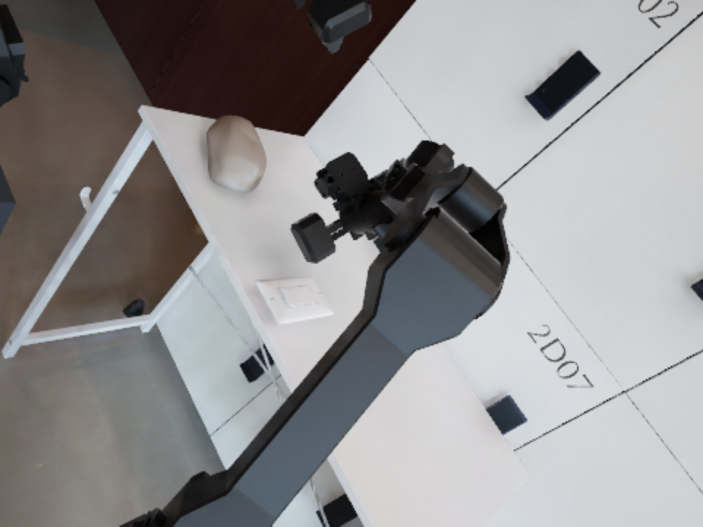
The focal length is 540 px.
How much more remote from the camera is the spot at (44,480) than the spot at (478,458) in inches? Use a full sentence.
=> Measured from the camera, the spot at (44,480) sits behind the spot at (478,458) by 10.5 inches.
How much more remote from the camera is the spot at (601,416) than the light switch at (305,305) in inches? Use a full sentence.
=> Measured from the camera, the spot at (601,416) sits behind the light switch at (305,305) by 4.6 inches.
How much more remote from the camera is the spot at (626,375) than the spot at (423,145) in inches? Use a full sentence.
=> Measured from the camera, the spot at (626,375) sits behind the spot at (423,145) by 6.0 inches.
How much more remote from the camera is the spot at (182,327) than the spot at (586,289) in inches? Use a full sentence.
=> Measured from the camera, the spot at (182,327) sits behind the spot at (586,289) by 23.7 inches.
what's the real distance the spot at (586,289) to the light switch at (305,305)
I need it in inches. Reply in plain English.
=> Straight-line distance, the spot at (586,289) to the light switch at (305,305): 17.9 inches.
